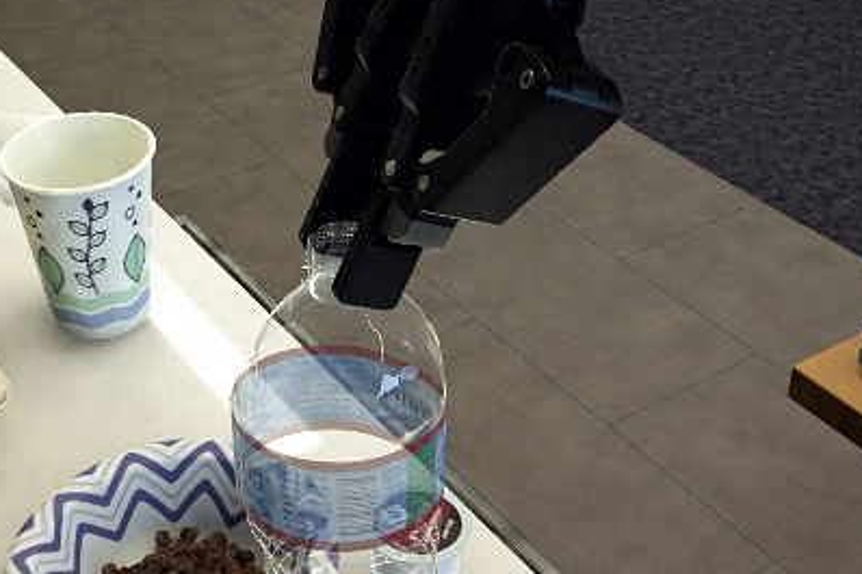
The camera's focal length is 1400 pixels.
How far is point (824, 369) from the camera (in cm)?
96.5
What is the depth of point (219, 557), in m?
0.663
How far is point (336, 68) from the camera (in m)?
0.444
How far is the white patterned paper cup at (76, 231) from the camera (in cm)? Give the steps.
Real size ≈ 13.3 cm
Edges: (76, 113), (76, 337)
Size in the image = 337 - 113 = 224 px
Distance from the camera = focal length × real size / size in the image = 1400 × 13.3 / 224 = 83.1 cm
